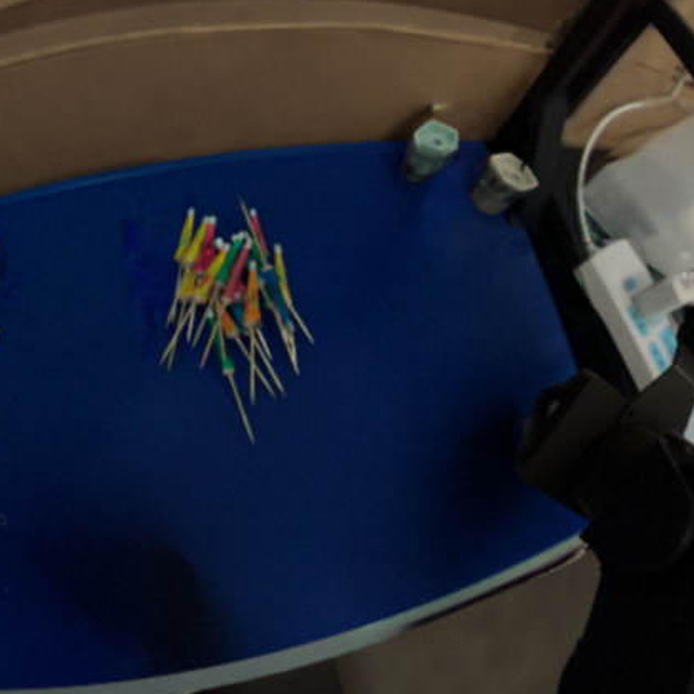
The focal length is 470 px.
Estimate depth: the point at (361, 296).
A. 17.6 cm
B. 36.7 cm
B
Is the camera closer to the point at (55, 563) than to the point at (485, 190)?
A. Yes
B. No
A
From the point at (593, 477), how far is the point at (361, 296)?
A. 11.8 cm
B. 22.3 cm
B
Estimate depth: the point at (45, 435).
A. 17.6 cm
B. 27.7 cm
B
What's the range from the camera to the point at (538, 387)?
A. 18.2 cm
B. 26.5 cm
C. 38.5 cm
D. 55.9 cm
C
